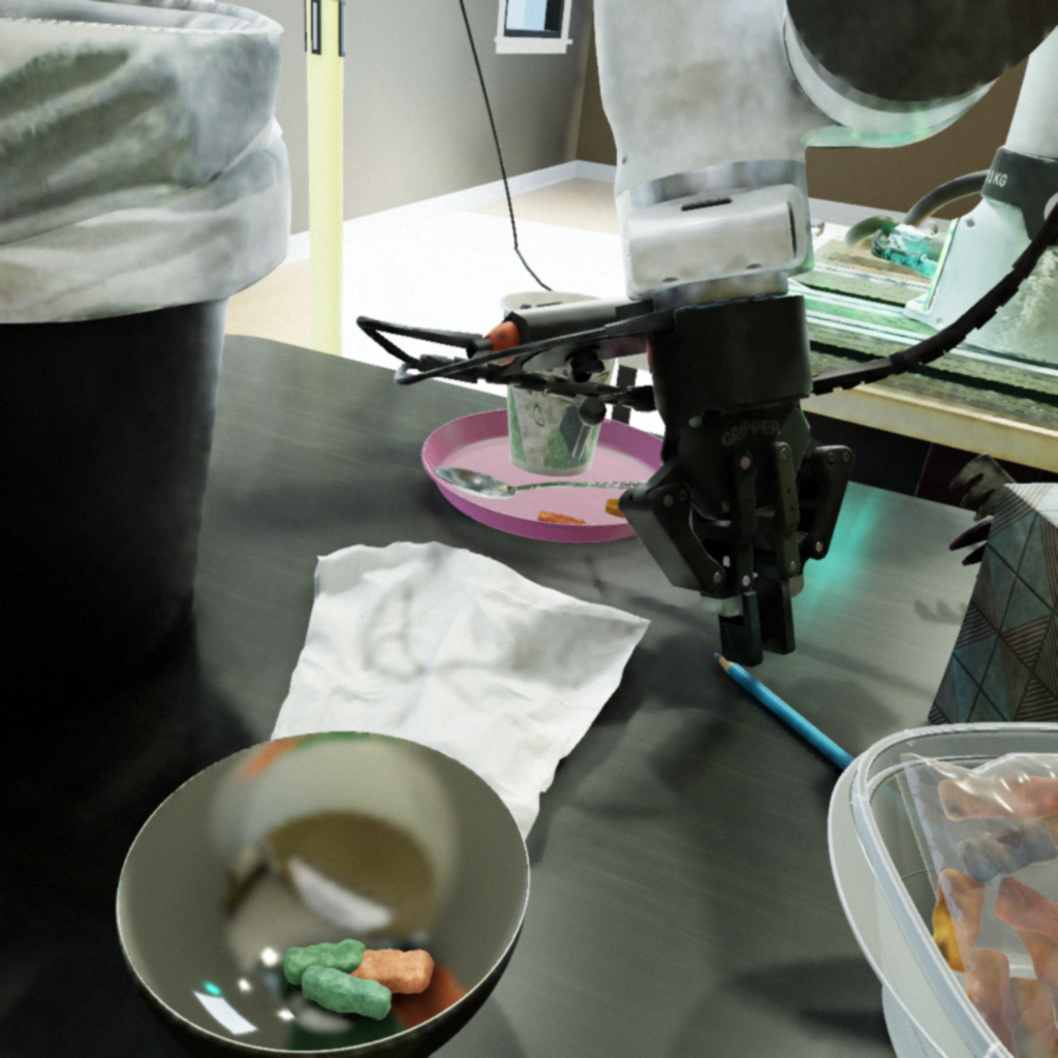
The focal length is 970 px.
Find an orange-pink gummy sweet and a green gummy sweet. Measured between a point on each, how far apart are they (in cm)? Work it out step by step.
Orange-pink gummy sweet: pixel (410, 973), depth ≈ 31.8 cm
Green gummy sweet: pixel (341, 991), depth ≈ 31.6 cm
Offset across the image ≈ 2.3 cm
Depth offset = 31.8 - 31.6 = 0.2 cm
Straight-line distance = √(offset across the image² + depth offset²) = √(2.3² + 0.2²) = 2.3 cm
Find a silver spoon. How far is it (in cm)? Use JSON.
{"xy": [496, 488], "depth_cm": 65.9}
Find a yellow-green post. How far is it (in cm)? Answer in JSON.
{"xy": [323, 258], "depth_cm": 187.4}
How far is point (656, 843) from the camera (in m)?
0.398
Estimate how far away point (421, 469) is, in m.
0.686
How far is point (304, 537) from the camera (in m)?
0.587
